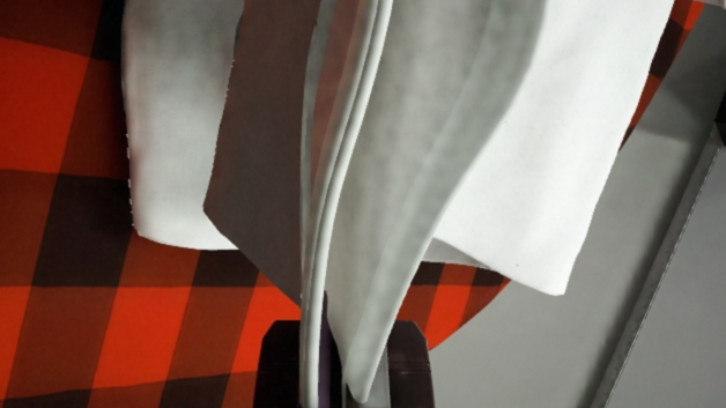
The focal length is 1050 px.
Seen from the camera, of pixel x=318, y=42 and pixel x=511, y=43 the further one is pixel x=318, y=42.
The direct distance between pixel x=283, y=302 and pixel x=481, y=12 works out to 14.0 inches.
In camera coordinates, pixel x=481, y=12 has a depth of 5.2 inches.
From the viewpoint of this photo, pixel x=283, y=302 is 18.8 inches away.
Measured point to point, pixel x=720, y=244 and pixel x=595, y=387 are 10.4 inches apart.
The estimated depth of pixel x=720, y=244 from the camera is 57.1 inches.
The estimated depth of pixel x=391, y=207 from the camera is 5.8 inches.
